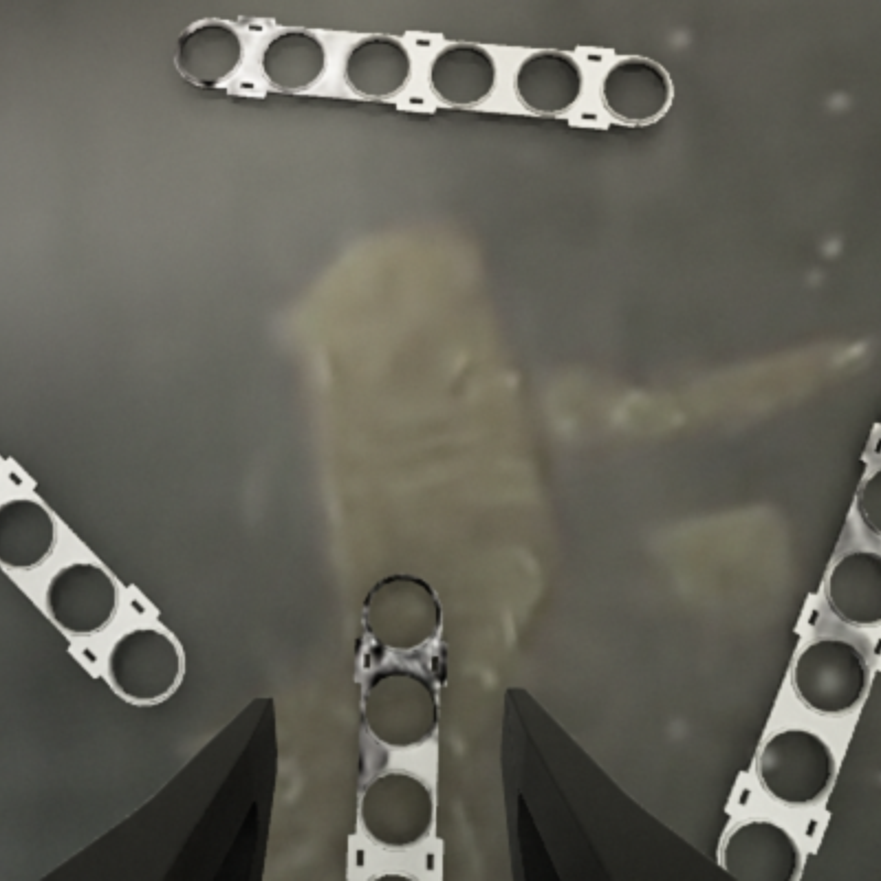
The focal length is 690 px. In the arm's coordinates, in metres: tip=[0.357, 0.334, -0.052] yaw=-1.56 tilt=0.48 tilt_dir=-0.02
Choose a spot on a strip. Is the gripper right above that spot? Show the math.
Strip: pixel (426, 769)
Spot straight below the gripper: (388, 669)
Error right in the picture ≈ 0.009 m
Error up in the picture ≈ -0.020 m
Picture right, in the arm's axes = (cos(yaw), sin(yaw)) = (cos(-1.56), sin(-1.56)) = (0.011, -1.000)
Picture up, in the arm's axes = (-sin(yaw), cos(yaw)) = (1.000, 0.011)
Move = error right × picture right + error up × picture up = 0.009 × (0.011, -1.000) + (-0.020) × (1.000, 0.011) = (-0.020, -0.009) m
Goal = tip + move = (0.357, 0.334) + (-0.020, -0.009) = (0.337, 0.325) m
Length of the move = √((-0.020)² + (-0.009)²) = 0.022 m
Lined up (within 0.02 m)? 0.022 ≥ 0.02, so no
